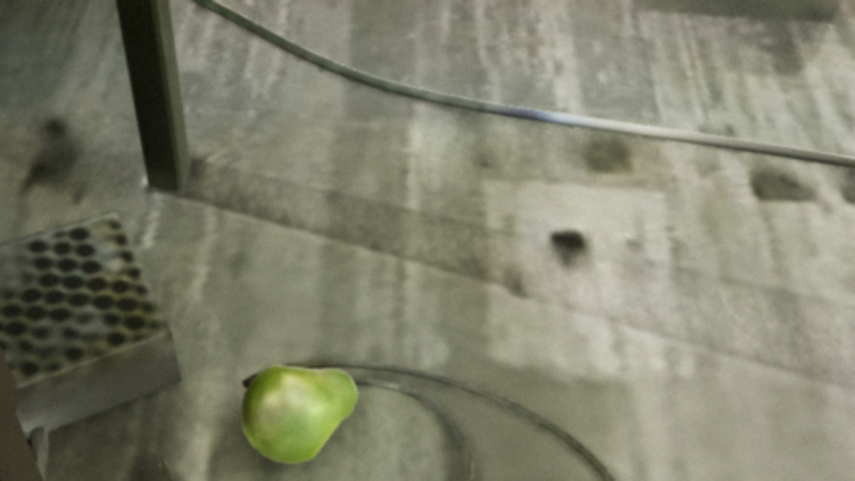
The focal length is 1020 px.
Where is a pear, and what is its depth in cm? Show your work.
Position in the image: (295, 414)
Endpoints: (240, 411), (344, 418)
Size in pixels = sqrt((344 - 240)^2 + (418 - 411)^2) = 104 px
Actual size ≈ 7.3 cm
Distance = focal length * actual size / size in pixels = 1020 * 7.3 / 104 = 71.6 cm
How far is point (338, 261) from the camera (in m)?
0.86
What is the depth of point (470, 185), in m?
0.93
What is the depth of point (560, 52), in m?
1.07
